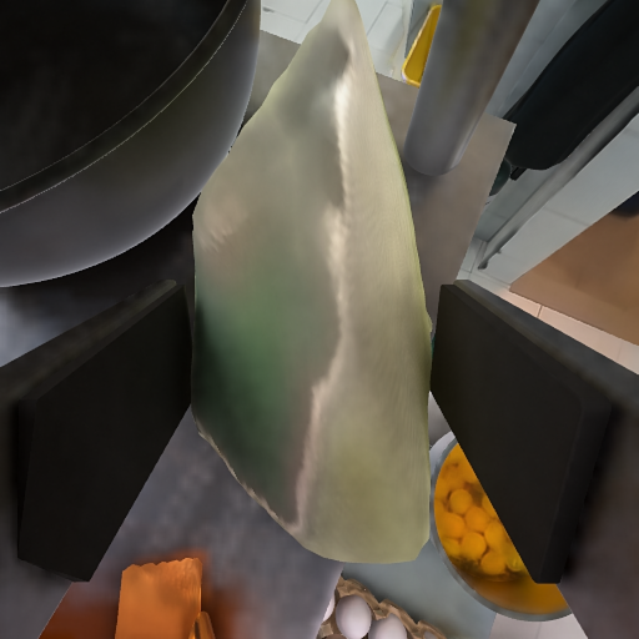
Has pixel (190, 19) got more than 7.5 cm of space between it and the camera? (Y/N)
Y.
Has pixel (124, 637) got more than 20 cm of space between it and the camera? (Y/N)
N.
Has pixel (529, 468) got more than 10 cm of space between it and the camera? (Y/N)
N.
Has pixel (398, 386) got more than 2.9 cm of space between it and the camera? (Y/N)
Y.
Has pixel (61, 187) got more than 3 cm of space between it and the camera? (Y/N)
Y.
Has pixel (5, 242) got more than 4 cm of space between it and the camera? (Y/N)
Y.
